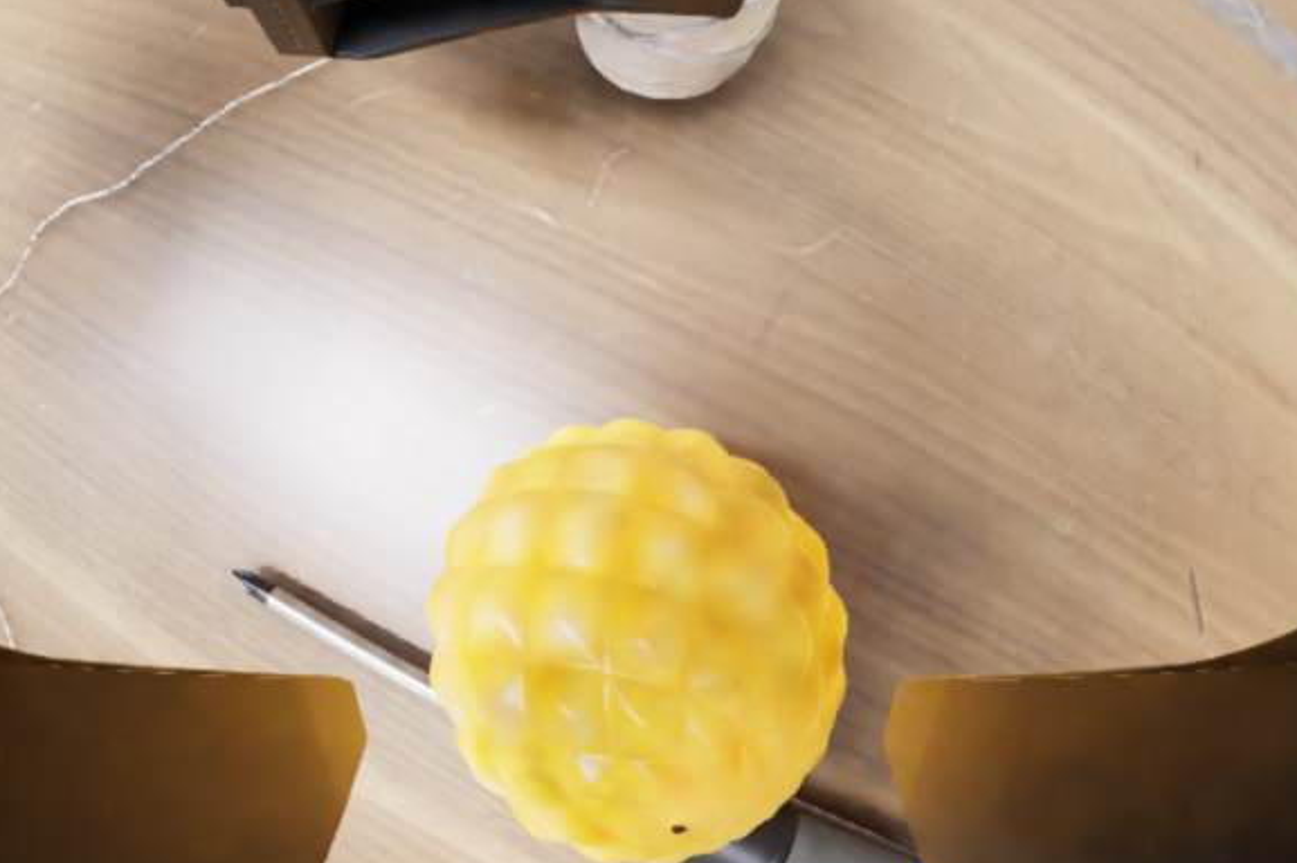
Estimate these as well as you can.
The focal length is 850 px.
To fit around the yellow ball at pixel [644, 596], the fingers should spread 8.1 cm.
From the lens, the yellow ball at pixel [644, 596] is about 13.9 cm away.
